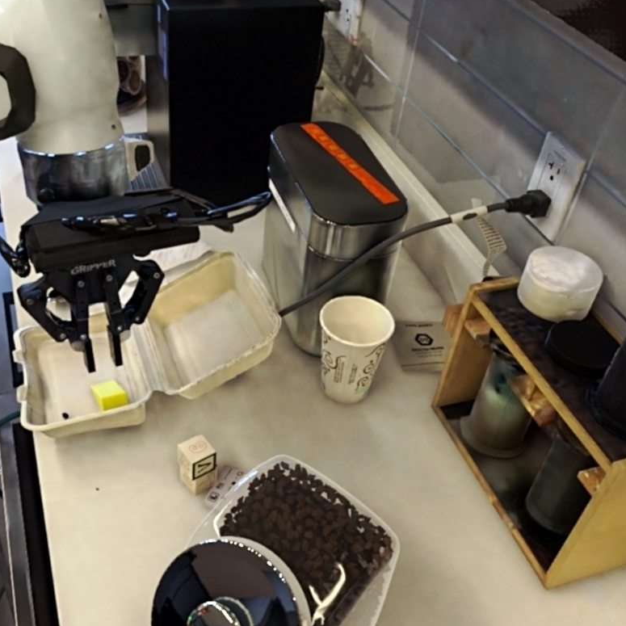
(1) Along the viewing direction, how far away is the short white cylinder @ (x=552, y=278)?
A: 807 millimetres
B: 1649 millimetres
C: 3372 millimetres
Solution: A
(2) Could you check which is nearer to the camera, point (x=301, y=48) or the steel bin @ (x=304, y=220)?
A: the steel bin @ (x=304, y=220)
B: point (x=301, y=48)
Solution: A
(3) camera to point (x=322, y=371) distance pls
A: 669 millimetres
B: 1973 millimetres
C: 1376 millimetres
D: 959 millimetres
Solution: D
(4) Along the camera's viewing axis, how much farther is point (x=323, y=452) than point (x=68, y=132)?
A: 3150 millimetres
B: 1452 millimetres
C: 309 millimetres
D: 669 millimetres
Solution: C
(5) What's the straight distance from the short white cylinder @ (x=552, y=278) over to the black disc @ (x=569, y=337)?
A: 98 millimetres
B: 66 millimetres
C: 147 millimetres
D: 220 millimetres
Solution: B
(6) At what distance from the camera does the paper cup @ (x=358, y=324) appear?
A: 465 millimetres
B: 965 millimetres
Solution: B
(7) From the camera, how far is point (x=262, y=411)?
A: 665 millimetres
B: 334 millimetres
C: 938 millimetres
D: 471 millimetres
Solution: C
